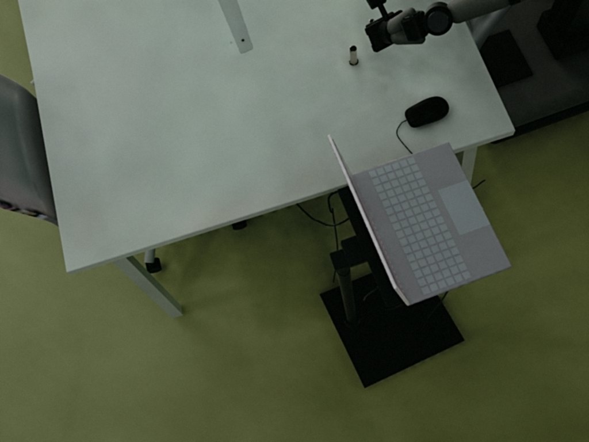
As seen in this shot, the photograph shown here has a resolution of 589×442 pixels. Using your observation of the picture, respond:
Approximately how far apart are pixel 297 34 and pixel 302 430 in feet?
4.173

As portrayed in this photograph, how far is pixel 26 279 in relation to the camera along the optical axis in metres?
2.398

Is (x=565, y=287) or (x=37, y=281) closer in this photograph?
(x=565, y=287)

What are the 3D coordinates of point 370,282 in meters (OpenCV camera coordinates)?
(0.266, 0.218, 2.224)

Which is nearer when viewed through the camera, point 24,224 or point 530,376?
point 530,376

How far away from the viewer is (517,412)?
2059mm

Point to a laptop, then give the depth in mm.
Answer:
[412,199], 1359 mm

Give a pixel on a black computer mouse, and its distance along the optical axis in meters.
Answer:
(421, 111), 1.586 meters

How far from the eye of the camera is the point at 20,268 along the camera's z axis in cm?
241.5

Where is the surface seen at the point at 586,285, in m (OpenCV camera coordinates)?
(0.999, 0.221, 2.157)

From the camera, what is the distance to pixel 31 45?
1824 mm

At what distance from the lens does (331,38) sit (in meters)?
1.718

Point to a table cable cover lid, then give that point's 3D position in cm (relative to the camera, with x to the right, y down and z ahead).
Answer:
(236,14), at (-16.4, -58.1, 177.5)

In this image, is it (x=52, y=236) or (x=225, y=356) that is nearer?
(x=225, y=356)

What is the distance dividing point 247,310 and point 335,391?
42.0 cm

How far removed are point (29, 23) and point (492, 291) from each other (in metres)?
1.711

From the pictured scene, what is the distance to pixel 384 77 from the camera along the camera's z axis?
1663 mm

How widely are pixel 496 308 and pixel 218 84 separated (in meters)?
1.208

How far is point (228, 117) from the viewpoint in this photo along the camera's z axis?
1.680m

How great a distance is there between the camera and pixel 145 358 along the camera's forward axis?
2253mm
